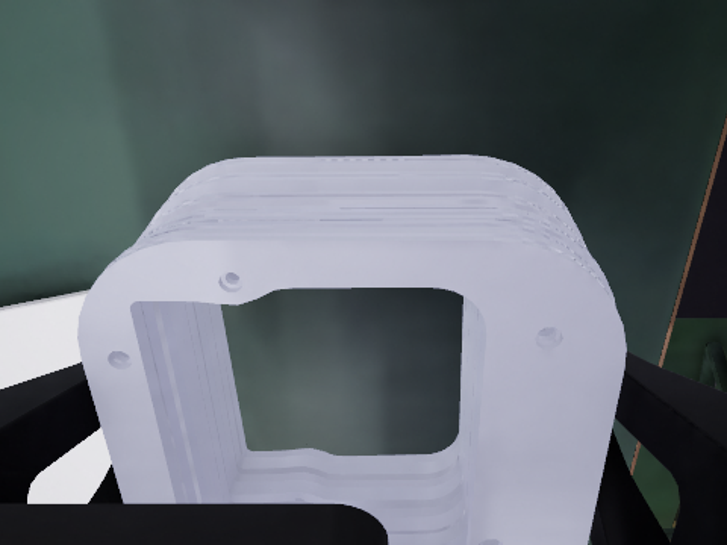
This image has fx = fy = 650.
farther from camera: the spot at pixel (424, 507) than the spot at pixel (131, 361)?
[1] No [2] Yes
[2]
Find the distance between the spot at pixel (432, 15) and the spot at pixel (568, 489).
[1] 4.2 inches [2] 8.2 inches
[1]
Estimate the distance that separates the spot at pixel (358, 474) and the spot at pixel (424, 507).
0.7 inches
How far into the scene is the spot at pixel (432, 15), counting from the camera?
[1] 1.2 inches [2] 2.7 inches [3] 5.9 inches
[3]
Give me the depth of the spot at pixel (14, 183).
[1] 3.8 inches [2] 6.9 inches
[2]
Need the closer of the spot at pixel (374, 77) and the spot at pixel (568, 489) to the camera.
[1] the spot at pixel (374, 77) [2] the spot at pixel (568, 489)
[2]
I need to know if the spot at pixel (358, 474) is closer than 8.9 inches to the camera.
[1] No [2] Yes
[2]
